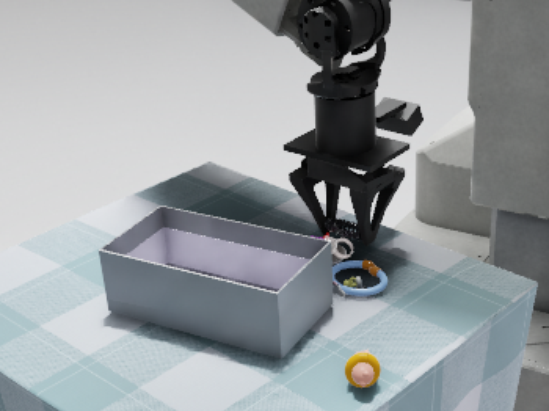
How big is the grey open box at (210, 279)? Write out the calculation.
Actual size ≈ 21.4 cm
Endpoints: (99, 256), (332, 305)
Apparent size = √((332 - 99)² + (305 - 256)²) = 238 px
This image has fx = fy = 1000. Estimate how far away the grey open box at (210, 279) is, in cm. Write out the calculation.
Distance from the camera = focal length · actual size / apparent size = 1000 · 21.4 / 238 = 89.9 cm
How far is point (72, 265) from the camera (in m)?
1.010
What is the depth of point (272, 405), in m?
0.791
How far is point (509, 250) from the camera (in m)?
1.233
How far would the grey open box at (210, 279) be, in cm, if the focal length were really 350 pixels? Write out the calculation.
Distance from the camera = focal length · actual size / apparent size = 350 · 21.4 / 238 = 31.5 cm
